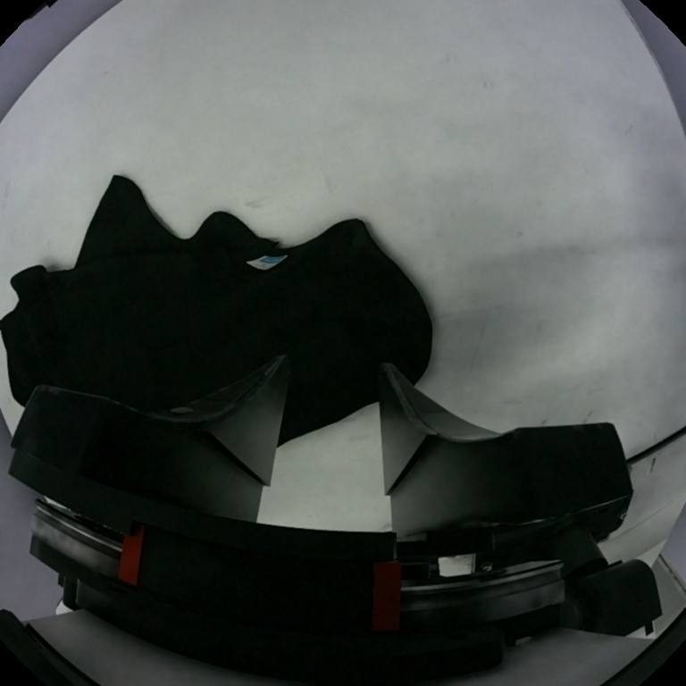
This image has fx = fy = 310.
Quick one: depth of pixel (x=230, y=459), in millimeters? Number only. 82
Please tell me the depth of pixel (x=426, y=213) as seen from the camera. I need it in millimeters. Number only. 201
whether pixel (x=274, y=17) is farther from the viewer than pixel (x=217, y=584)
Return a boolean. true
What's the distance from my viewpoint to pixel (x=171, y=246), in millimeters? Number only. 220
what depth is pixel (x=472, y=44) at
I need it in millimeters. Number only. 156
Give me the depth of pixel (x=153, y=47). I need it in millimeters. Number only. 172
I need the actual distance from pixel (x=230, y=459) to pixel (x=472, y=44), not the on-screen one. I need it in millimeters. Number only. 321
